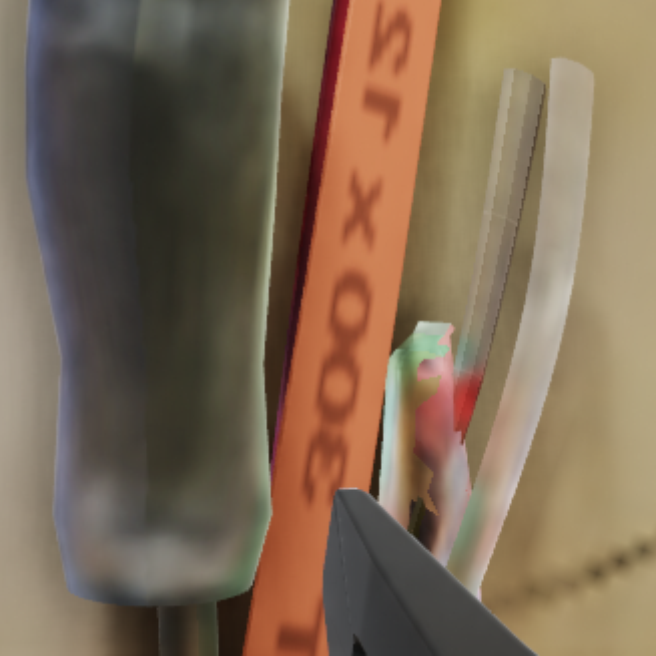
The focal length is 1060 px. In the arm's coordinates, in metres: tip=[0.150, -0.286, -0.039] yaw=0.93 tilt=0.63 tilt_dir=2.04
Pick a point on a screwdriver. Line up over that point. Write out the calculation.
Screwdriver: at (107, 55)
Going straight down, the gripper lands at: (96, 508)
Error right in the image ≈ -0.001 m
Error up in the image ≈ 0.052 m
Image right, in the arm's axes = (cos(yaw), sin(yaw)) = (cos(0.93), sin(0.93)) = (0.598, 0.802)
Image up, in the arm's axes = (-sin(yaw), cos(yaw)) = (-0.802, 0.598)
Move = error right × image right + error up × image up = -0.001 × (0.598, 0.802) + 0.052 × (-0.802, 0.598) = (-0.042, 0.030) m
Goal = tip + move = (0.150, -0.286) + (-0.042, 0.030) = (0.108, -0.256) m
Distance to move = √((-0.042)² + 0.030²) = 0.052 m
Lined up before the move (within 0.02 m)? 0.052 ≥ 0.02, so no
